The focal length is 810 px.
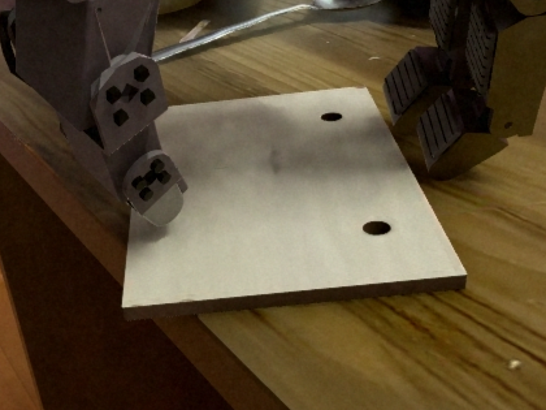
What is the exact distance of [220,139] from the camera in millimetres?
340

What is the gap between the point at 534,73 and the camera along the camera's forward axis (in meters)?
0.27

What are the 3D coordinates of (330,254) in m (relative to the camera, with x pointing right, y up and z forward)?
(0.018, -0.016, 0.259)

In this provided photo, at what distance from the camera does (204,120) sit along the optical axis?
358mm

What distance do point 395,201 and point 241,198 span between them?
0.05m

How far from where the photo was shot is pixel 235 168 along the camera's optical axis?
1.036 ft

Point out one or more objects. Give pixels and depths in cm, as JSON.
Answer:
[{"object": "pale wooden board", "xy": [317, 202], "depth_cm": 28.9}, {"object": "metal spoon", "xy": [351, 1], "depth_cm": 51.1}]

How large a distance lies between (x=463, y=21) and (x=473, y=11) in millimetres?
18

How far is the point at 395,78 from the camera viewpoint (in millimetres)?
329

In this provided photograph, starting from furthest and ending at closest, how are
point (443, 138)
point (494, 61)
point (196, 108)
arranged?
point (196, 108) > point (443, 138) > point (494, 61)

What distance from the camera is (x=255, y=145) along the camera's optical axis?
1.093ft

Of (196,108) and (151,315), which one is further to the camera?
(196,108)

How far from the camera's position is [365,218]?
0.28 m

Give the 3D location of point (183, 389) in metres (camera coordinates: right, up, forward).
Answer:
(-0.094, -0.195, 0.835)

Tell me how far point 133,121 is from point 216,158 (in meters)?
0.12

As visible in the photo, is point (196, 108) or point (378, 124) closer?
point (378, 124)

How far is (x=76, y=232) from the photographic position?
1.097ft
